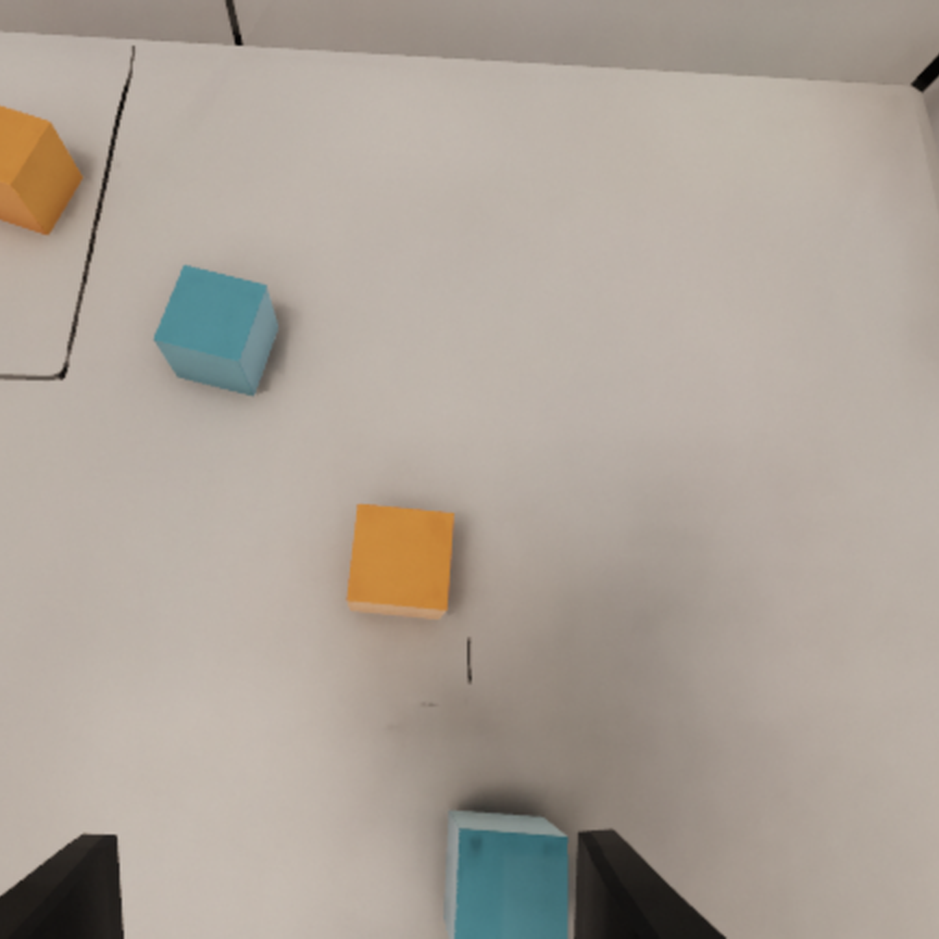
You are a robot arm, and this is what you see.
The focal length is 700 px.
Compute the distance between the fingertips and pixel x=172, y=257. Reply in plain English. Approximately 33.1 cm.
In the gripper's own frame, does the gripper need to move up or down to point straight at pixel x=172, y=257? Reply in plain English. In the tool frame, pointing straight at pixel x=172, y=257 requires the gripper to move up.
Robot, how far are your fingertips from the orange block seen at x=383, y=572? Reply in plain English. Around 17.3 cm to the orange block seen at x=383, y=572.
